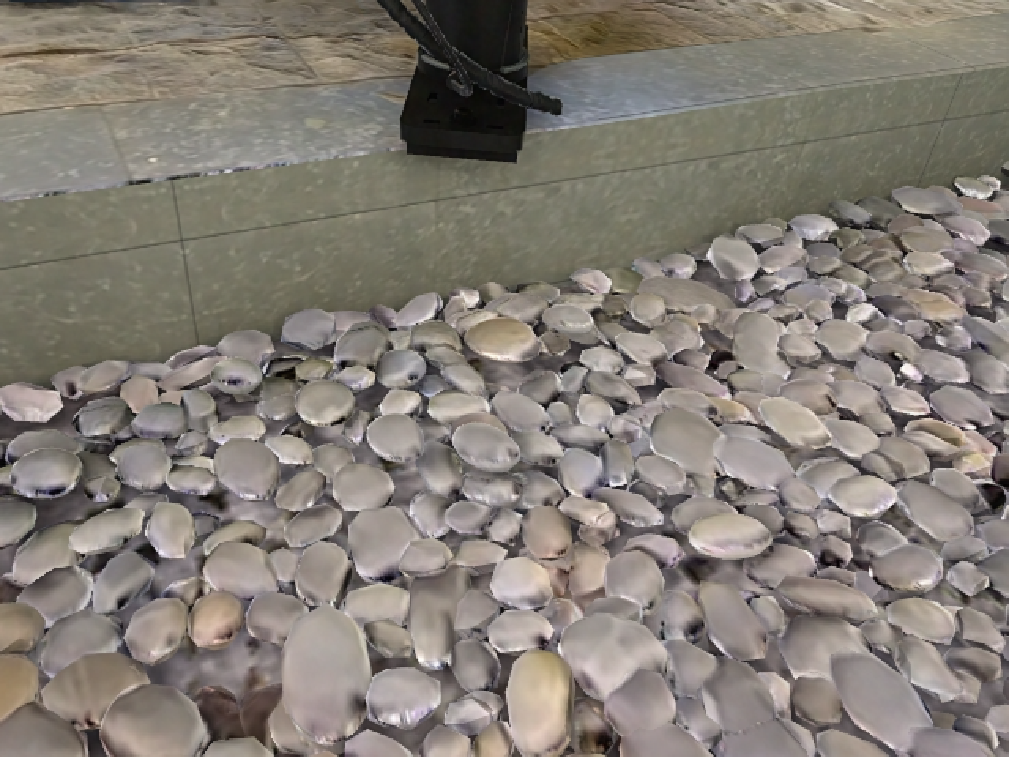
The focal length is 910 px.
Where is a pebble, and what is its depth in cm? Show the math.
Pixel: (470, 443)
Endpoints: (455, 431), (516, 462)
Size in pixels = √((516 - 455)² + (462 - 431)²) = 68 px
Real size ≈ 3.7 cm
Depth = focal length · real size / size in pixels = 910 · 3.7 / 68 = 49.5 cm
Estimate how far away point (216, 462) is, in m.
0.458
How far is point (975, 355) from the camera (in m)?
0.580
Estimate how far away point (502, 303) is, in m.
0.580
